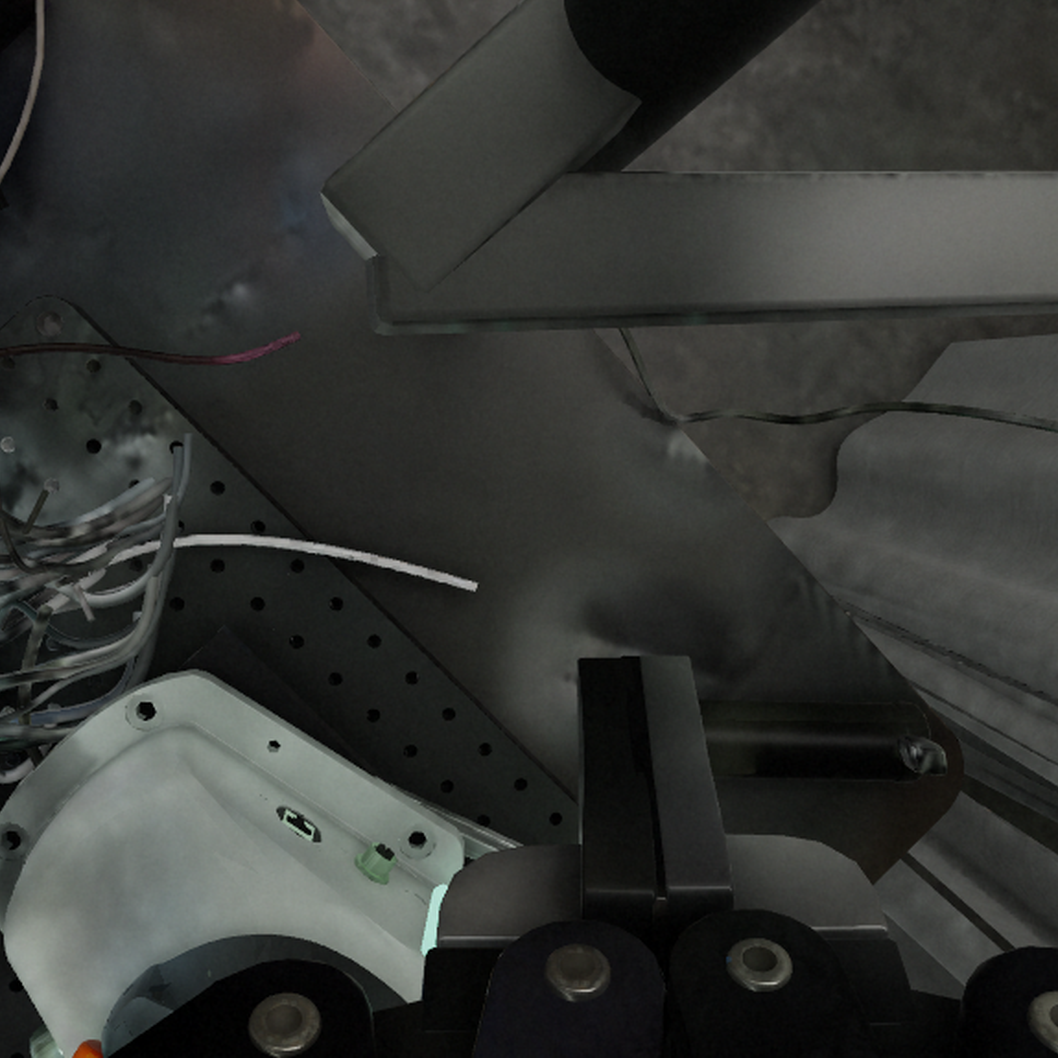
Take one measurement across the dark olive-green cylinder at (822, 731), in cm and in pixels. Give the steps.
Real size ≈ 3.8 cm
Endpoints: (822, 779), (823, 702)
Apparent size = √((823 - 822)² + (779 - 702)²) = 77 px
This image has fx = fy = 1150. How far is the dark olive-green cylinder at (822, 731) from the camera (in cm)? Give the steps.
Distance from the camera = focal length × real size / apparent size = 1150 × 3.8 / 77 = 56.8 cm
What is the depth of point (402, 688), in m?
0.551
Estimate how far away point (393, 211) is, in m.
0.149
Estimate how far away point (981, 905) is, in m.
0.860
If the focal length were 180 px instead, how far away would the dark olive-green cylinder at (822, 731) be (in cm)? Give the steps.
Distance from the camera = focal length × real size / apparent size = 180 × 3.8 / 77 = 8.9 cm
